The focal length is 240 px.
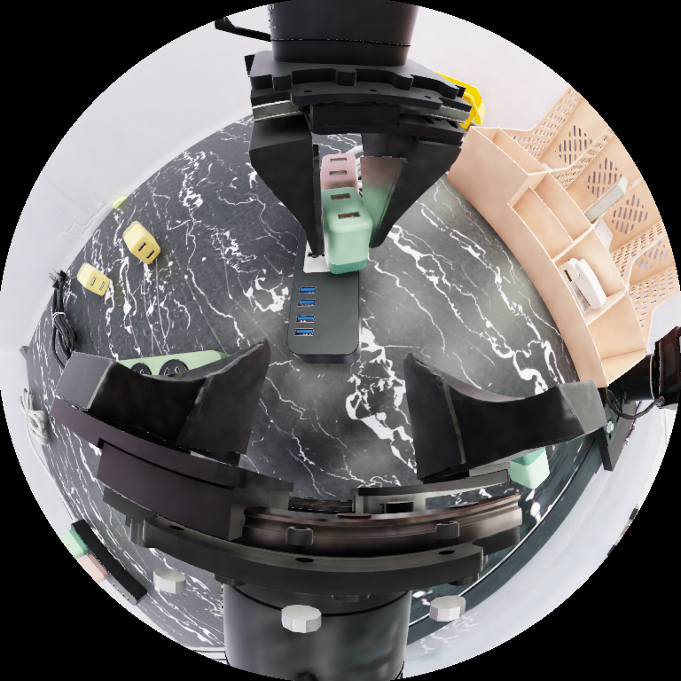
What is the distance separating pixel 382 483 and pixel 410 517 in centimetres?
17.2

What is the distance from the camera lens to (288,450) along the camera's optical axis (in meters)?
0.175

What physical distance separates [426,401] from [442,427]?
22 millimetres

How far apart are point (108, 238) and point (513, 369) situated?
1.910 feet

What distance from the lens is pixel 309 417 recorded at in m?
0.181

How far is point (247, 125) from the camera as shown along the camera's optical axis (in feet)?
0.887

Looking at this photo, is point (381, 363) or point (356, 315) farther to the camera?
point (381, 363)

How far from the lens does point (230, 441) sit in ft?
0.311

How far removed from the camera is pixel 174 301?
0.201m

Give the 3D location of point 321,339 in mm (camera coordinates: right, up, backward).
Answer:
(-12, 1, -153)

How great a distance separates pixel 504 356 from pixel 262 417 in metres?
0.228

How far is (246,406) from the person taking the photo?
0.113 m

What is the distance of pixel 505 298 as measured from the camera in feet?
0.672

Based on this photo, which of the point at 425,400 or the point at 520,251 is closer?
the point at 425,400

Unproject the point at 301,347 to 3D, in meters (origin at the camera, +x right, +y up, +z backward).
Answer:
(-0.025, -0.004, -0.153)

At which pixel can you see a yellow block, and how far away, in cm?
[132, 235], 17.4 cm

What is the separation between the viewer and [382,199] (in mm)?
100

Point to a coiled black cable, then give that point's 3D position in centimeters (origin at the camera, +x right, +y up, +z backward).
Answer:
(72, 348), at (-35.6, -1.0, -16.7)

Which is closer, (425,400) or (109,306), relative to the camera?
(425,400)

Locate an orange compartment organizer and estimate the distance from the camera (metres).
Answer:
(537,221), 0.180 metres
